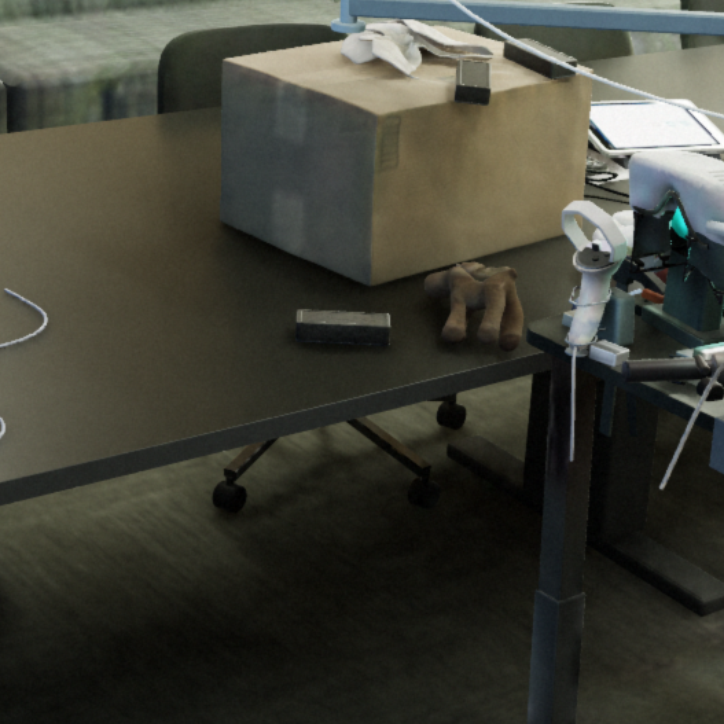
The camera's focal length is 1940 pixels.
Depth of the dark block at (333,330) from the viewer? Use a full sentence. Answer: From the viewpoint of this photo, the dark block at (333,330) is 2.62 m away.
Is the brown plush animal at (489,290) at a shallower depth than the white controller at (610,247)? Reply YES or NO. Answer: NO.
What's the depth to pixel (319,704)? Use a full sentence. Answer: Pixel (319,704) lies at roughly 3.14 m from the camera.
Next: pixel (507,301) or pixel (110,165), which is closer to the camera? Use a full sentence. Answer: For pixel (507,301) versus pixel (110,165), closer to the camera is pixel (507,301).
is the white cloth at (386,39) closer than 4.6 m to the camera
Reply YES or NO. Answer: YES.
